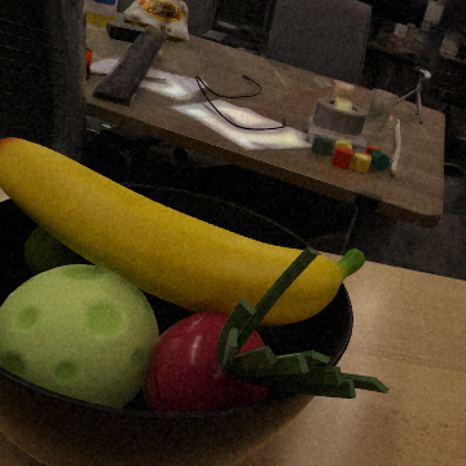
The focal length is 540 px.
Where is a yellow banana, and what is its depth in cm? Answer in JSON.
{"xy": [170, 267], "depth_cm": 21.5}
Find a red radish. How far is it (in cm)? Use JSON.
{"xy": [218, 360], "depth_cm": 19.9}
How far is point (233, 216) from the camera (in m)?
0.311
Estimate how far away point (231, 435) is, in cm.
18.1
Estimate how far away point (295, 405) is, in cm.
19.6
